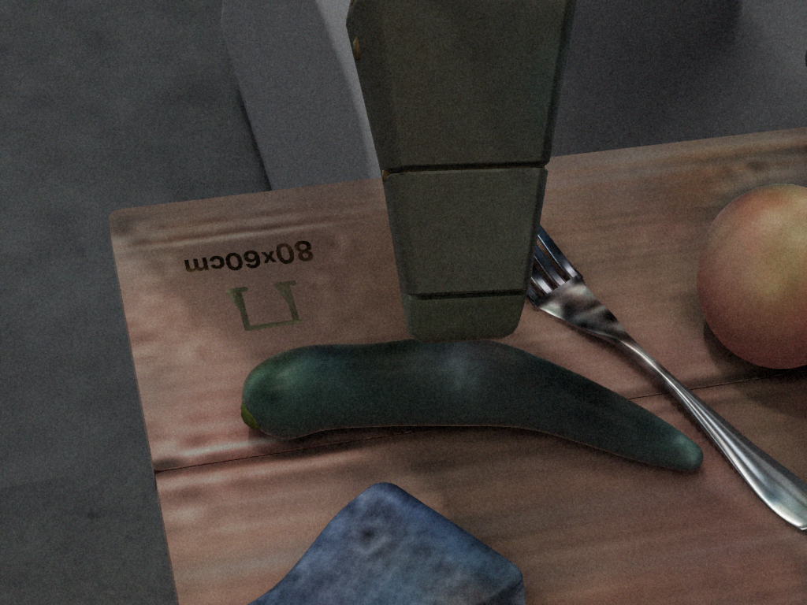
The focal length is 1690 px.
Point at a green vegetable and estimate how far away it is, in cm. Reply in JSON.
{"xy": [463, 393], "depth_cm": 65.2}
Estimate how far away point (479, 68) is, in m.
0.383
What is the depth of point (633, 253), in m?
0.751
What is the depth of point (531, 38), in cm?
38.3
